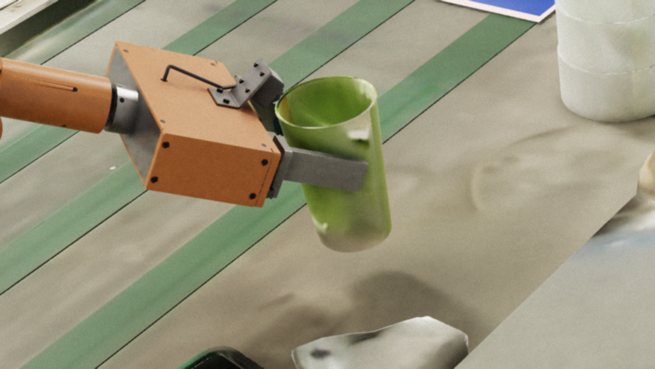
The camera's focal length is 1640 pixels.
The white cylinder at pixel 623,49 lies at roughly 139 cm from the camera.
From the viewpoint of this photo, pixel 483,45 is 158 cm away.
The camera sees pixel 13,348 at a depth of 129 cm.
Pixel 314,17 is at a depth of 169 cm.
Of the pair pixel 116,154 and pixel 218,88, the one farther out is pixel 116,154.
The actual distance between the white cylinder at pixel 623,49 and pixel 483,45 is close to 22 cm.
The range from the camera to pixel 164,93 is 116 cm.
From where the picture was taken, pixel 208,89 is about 119 cm away.
